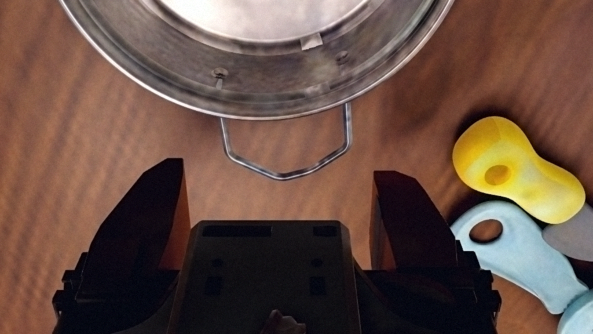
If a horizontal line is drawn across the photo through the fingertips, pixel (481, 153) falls above it.
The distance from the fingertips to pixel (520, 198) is 77 mm.
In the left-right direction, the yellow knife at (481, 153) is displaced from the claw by 60 mm to the right.
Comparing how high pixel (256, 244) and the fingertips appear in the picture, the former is lower.
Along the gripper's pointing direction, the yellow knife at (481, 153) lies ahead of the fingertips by 11 mm.
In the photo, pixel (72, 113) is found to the left of the gripper.
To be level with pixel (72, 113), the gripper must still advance 31 mm.
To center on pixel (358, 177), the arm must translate right.
